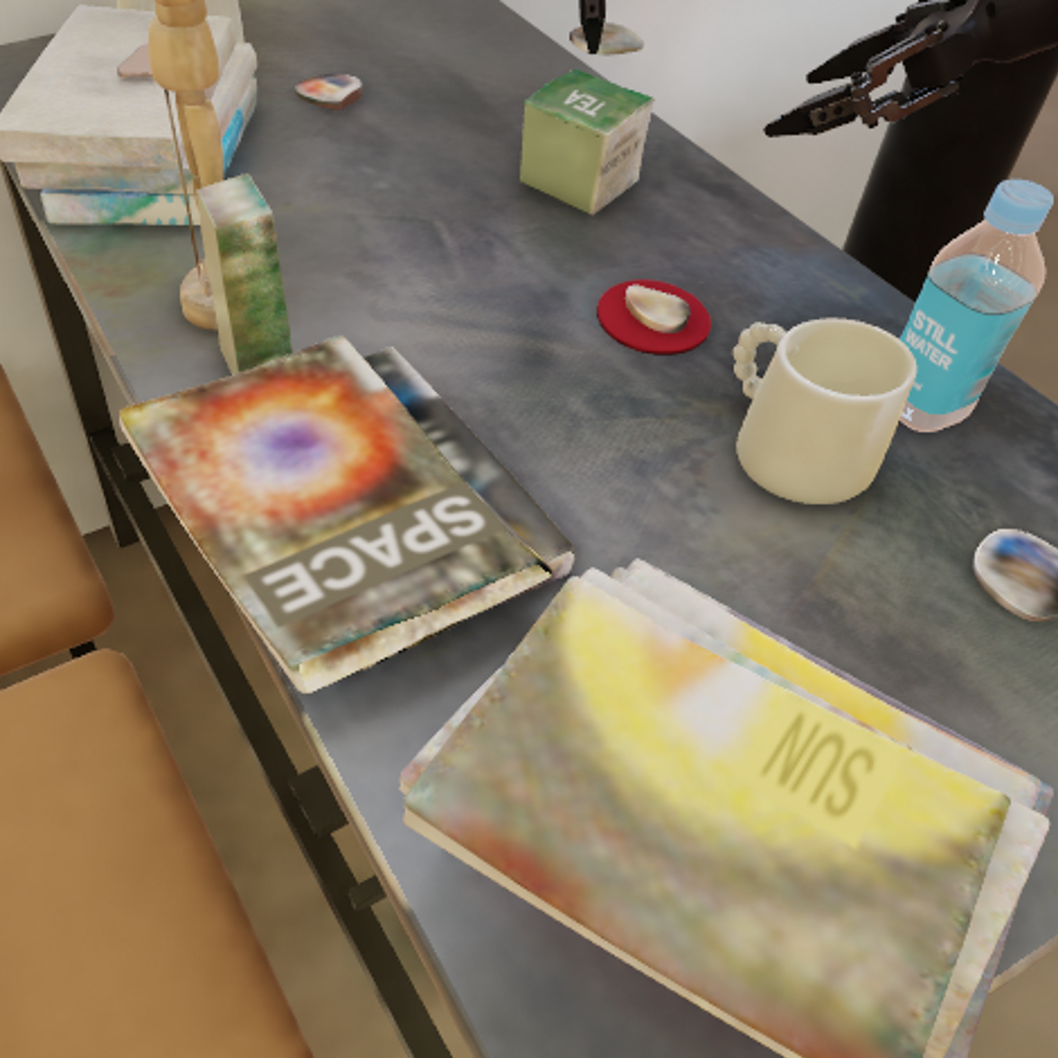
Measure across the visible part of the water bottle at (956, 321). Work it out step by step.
Real size: about 6.4 cm
Edge pixels: (917, 299), (1005, 348)
Size in the image = sqrt((1005 - 917)^2 + (348 - 299)^2) = 101 px
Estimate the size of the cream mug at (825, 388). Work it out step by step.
Real size: about 11.7 cm
Edge pixels: (825, 319), (825, 503)
Size in the image = 503 - 319 = 184 px
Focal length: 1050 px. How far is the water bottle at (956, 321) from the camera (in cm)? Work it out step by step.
Depth = focal length * real size / size in the image = 1050 * 6.4 / 101 = 66.5 cm
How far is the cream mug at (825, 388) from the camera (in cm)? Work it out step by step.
Depth = focal length * real size / size in the image = 1050 * 11.7 / 184 = 66.8 cm
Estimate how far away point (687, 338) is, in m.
0.788
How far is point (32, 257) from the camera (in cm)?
123.7
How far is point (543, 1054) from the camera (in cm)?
46.3
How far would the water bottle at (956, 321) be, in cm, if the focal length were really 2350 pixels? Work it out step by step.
Depth = focal length * real size / size in the image = 2350 * 6.4 / 101 = 148.9 cm
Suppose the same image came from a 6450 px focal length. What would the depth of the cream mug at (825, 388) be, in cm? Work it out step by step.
Depth = focal length * real size / size in the image = 6450 * 11.7 / 184 = 410.1 cm
